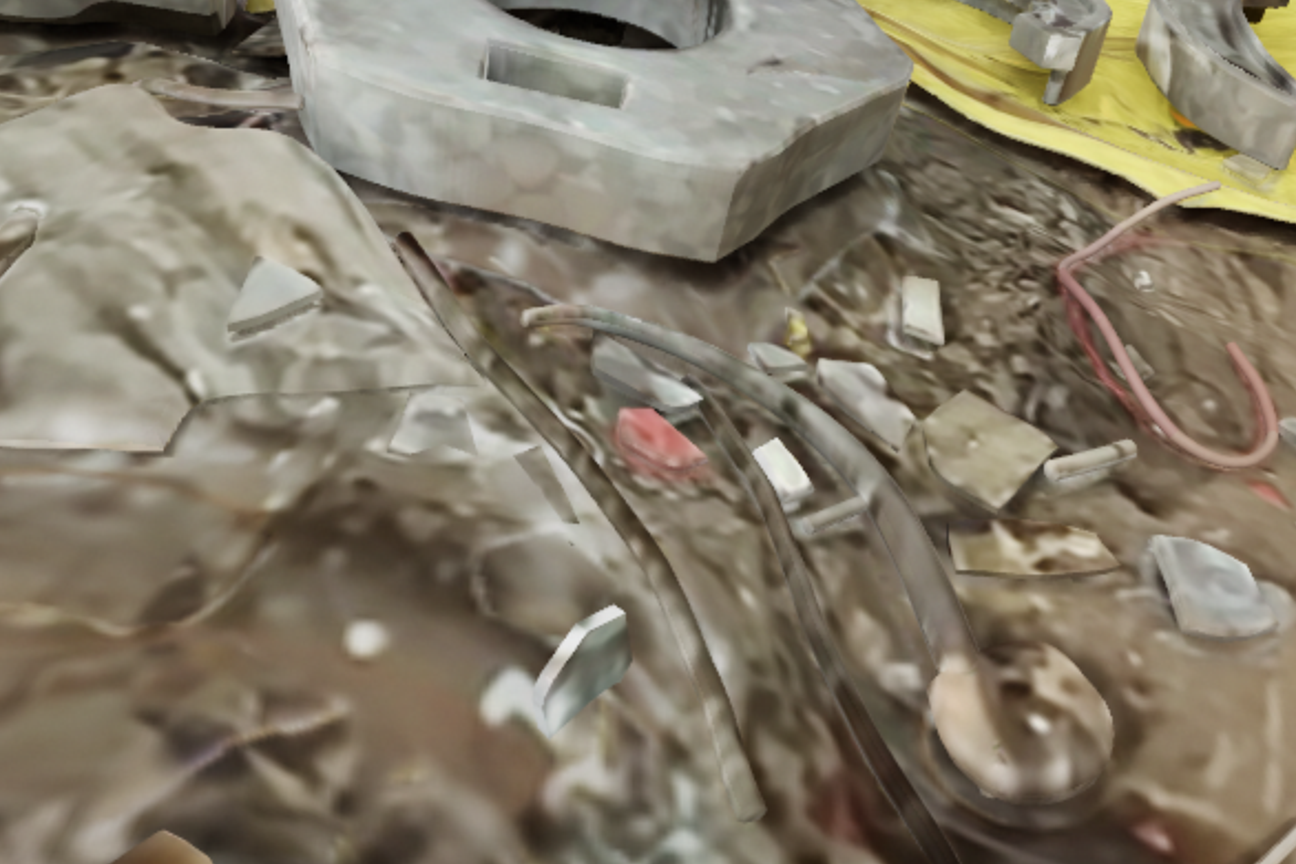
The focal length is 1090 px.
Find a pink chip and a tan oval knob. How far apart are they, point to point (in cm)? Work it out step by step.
Pink chip: pixel (669, 445), depth: about 23.2 cm
Tan oval knob: pixel (1053, 723), depth: about 19.9 cm
Offset across the image: about 8.8 cm
Depth offset = 23.2 - 19.9 = 3.3 cm
Distance = sqrt(offset across the image^2 + depth offset^2) = sqrt(8.8^2 + 3.3^2) = 9.4 cm
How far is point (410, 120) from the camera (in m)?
0.232
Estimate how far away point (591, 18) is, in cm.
34.2
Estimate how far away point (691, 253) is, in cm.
25.3
